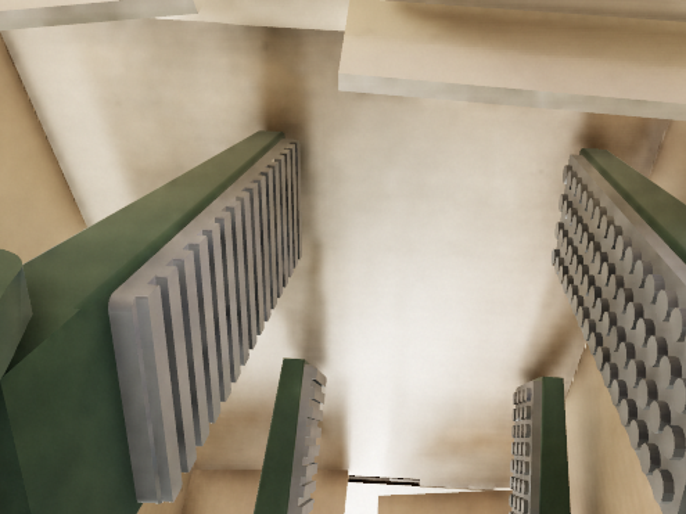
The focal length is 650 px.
distance left right from fingers to pixel (330, 196), in metres? Round it. Answer in JSON. Count right as positive. Answer: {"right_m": -0.02}
In the end effector's frame, what's the up/down move from the current aim to pixel (474, 387), in metres? Round it. Answer in JSON. Use signs: + is up. Answer: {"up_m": -0.06}
how far till the fingertips are even with pixel (474, 387)
Give it in metres. Round it. Answer in JSON. Answer: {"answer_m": 0.03}
what's the in-plane offset to pixel (446, 345) from the tool tip's line
Give it in metres. Round it. Answer in JSON. Count right and up as positive. Answer: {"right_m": 0.00, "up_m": -0.04}
Check: pixel (474, 387) lies to the left of the end effector? Answer in JSON. Answer: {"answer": false}
